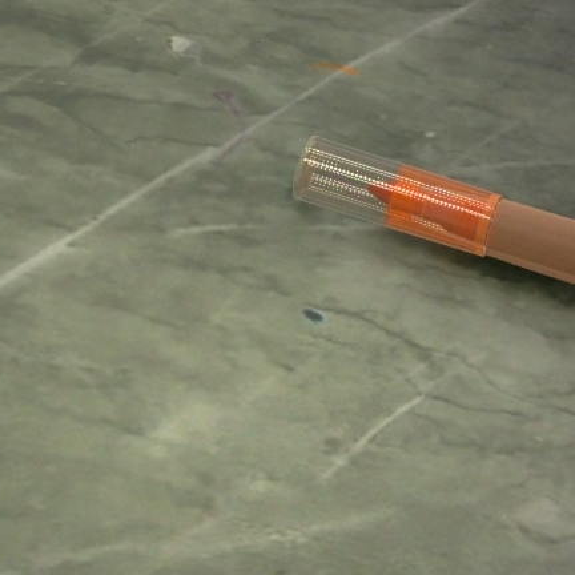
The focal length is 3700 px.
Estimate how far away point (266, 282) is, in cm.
71.9
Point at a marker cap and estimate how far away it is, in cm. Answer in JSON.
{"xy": [372, 196], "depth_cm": 72.5}
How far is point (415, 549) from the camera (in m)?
0.668
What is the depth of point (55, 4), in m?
0.780
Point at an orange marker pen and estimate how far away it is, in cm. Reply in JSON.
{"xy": [530, 234], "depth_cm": 71.7}
